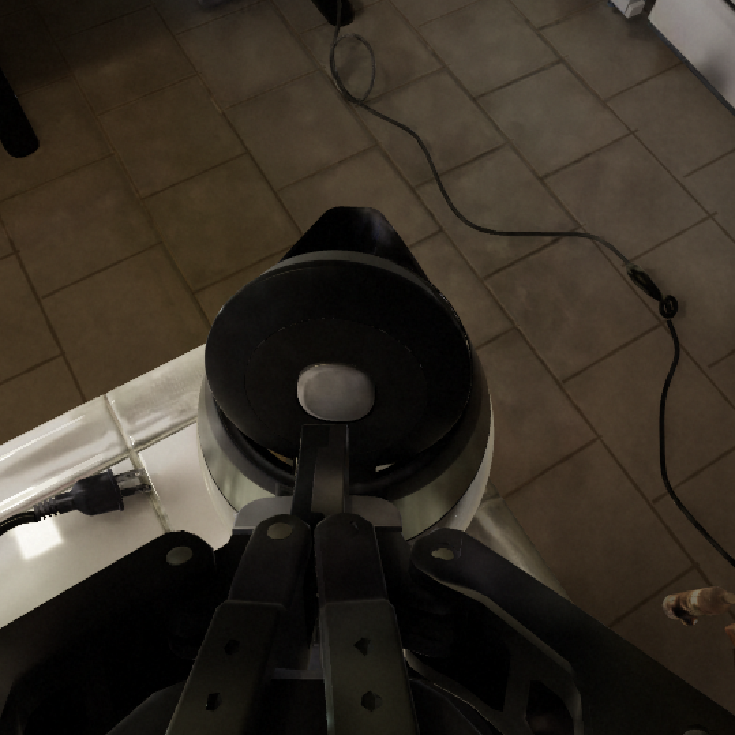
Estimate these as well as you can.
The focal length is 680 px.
| range the black power cord at (94, 492) to the surface at (692, 659) (metres) | 1.26 |
| range to the black power cord at (94, 492) (metres) | 0.43 |
| the surface at (146, 164) distance to camera (metres) | 1.71 |
| measured depth of the surface at (563, 127) (metres) | 1.79 |
| proximity winner the surface at (600, 420) vs the surface at (588, 186) | surface at (600, 420) |
